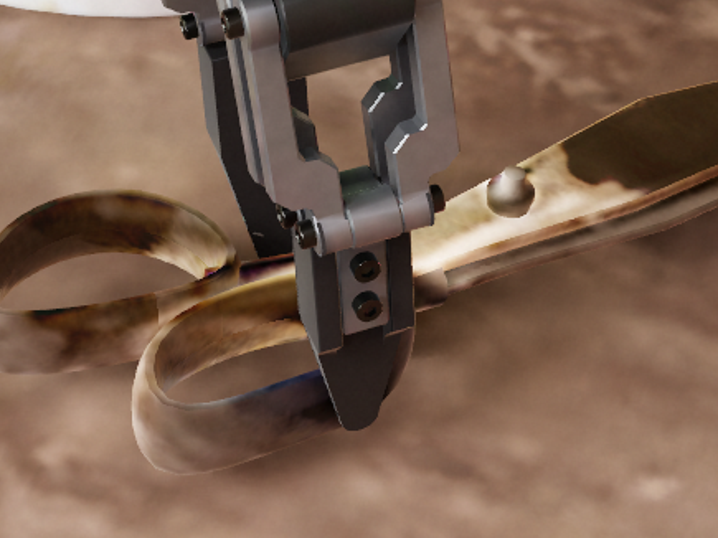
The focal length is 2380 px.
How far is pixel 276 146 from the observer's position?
0.426 m

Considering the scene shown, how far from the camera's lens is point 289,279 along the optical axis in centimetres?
50.8

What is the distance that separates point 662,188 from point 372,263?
121 mm

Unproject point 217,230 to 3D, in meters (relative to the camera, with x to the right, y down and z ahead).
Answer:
(-0.031, -0.008, 0.519)

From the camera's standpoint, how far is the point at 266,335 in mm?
515

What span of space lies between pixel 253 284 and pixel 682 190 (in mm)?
115

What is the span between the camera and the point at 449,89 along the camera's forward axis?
43.2 centimetres

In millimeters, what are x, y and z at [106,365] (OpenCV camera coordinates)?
(-54, 21, 510)

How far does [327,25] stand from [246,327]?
0.370 feet

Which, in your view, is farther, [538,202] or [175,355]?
[538,202]

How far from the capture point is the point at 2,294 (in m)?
0.515

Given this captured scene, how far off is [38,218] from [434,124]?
119mm

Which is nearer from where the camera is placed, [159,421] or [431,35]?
[431,35]

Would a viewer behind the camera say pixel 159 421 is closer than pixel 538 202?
Yes

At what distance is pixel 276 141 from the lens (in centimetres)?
42.5

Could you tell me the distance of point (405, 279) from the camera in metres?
0.463

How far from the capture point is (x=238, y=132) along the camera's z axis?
20.24 inches

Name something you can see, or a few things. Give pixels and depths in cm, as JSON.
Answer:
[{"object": "scissors", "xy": [70, 228], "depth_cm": 52.4}]
